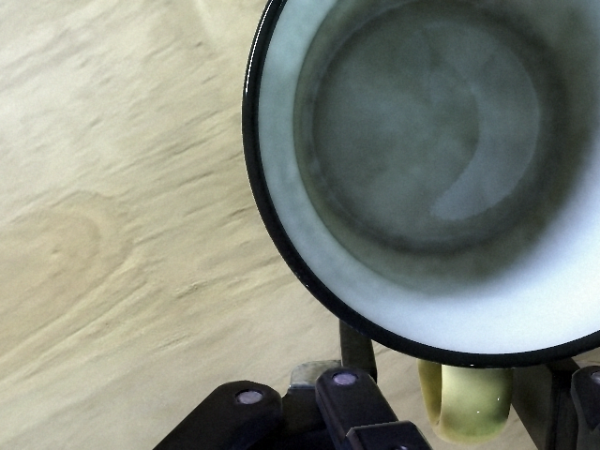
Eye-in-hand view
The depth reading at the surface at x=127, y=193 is 205 millimetres.
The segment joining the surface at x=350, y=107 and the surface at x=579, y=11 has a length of 67 millimetres.
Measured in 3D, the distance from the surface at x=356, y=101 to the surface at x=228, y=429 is 113 millimetres.
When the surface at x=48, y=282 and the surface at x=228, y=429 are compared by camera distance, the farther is the surface at x=48, y=282.
